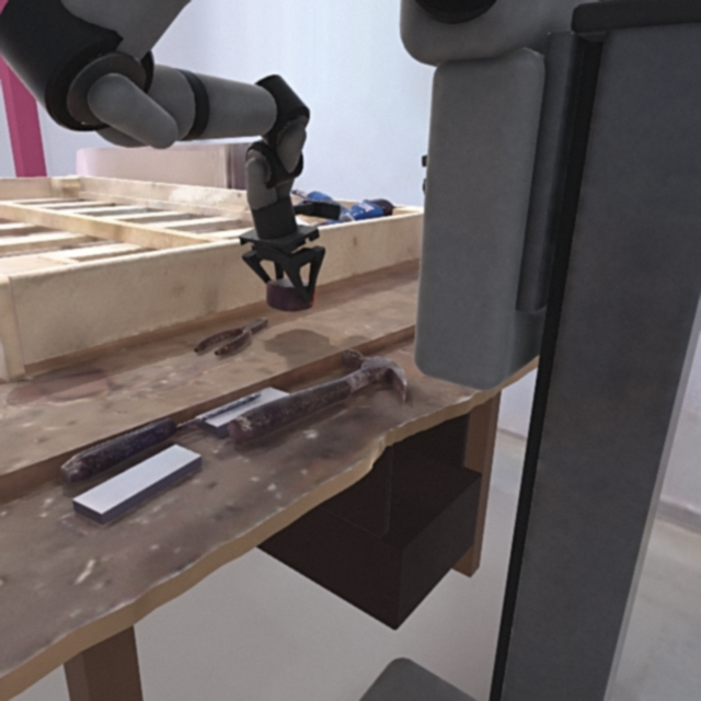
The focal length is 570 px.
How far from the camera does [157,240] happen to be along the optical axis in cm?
122.8

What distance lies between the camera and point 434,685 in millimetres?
1046

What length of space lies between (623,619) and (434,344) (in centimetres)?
31.6

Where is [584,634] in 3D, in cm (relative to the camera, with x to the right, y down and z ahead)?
(22.8, 27.7, 55.5)

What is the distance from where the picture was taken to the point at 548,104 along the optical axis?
0.446 m

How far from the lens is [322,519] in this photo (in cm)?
77.1

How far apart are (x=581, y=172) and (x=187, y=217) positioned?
1663mm

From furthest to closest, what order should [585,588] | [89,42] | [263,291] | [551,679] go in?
[263,291]
[551,679]
[585,588]
[89,42]

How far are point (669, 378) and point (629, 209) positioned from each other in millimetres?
137

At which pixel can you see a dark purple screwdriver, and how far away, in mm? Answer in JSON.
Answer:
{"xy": [80, 468], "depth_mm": 486}

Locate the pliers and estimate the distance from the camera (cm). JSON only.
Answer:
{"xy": [254, 325], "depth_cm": 83.7}

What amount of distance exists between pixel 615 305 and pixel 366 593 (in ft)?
1.641

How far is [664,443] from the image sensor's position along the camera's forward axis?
18.50 inches

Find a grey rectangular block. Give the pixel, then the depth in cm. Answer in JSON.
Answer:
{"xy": [159, 475], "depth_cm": 49.1}

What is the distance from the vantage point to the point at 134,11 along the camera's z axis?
1.251 ft

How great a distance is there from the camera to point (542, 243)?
47.6cm

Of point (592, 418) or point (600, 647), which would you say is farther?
point (600, 647)

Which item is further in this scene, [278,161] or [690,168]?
[278,161]

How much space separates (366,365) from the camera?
717 mm

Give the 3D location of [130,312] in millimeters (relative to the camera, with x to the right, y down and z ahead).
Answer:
(-286, -49, 743)
